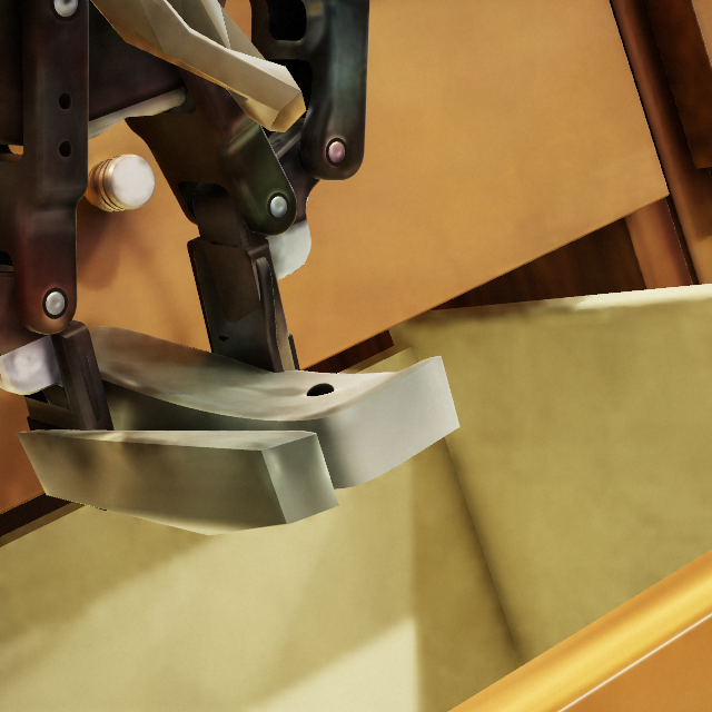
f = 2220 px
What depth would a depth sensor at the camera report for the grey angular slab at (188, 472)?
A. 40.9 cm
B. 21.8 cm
A
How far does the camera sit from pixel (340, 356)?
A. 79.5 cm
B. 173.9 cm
A
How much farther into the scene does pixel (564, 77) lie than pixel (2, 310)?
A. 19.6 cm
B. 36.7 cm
A
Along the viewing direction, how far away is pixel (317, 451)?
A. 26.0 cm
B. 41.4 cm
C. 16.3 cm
B
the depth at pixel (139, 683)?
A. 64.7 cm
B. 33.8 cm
A
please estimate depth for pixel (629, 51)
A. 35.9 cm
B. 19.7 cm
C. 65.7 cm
C
